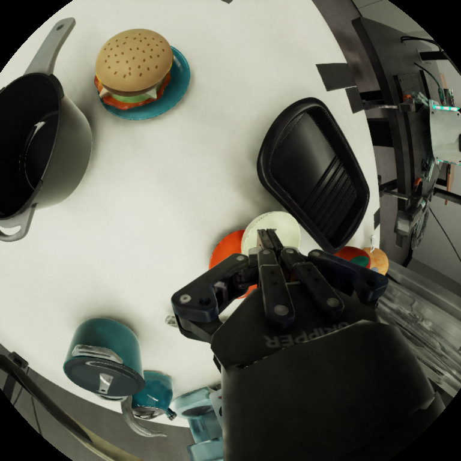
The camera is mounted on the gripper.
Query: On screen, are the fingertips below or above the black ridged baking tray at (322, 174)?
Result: Below.
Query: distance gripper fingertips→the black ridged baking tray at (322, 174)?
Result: Around 175 millimetres.
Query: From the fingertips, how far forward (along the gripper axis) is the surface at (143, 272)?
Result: Around 29 millimetres.
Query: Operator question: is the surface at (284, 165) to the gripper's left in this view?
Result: Nope.
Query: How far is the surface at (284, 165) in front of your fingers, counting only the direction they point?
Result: Around 98 millimetres.
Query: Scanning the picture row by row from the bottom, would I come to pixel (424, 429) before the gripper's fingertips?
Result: Yep.
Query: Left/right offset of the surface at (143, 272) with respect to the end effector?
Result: Left by 142 millimetres.
